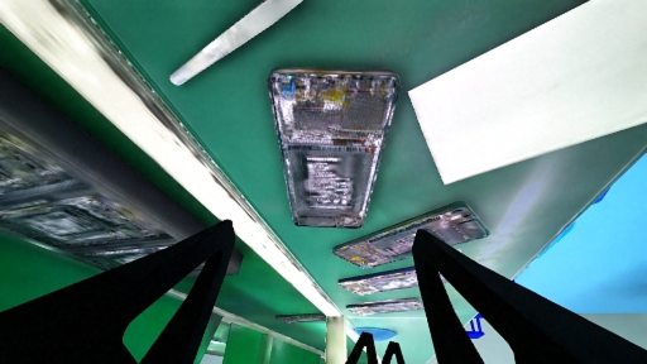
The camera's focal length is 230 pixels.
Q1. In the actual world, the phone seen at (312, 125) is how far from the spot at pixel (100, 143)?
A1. 18.5cm

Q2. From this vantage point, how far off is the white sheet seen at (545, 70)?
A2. 12.3cm

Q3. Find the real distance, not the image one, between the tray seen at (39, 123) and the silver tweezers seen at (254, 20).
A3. 17.7cm

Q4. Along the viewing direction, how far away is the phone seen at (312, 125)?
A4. 15.0cm

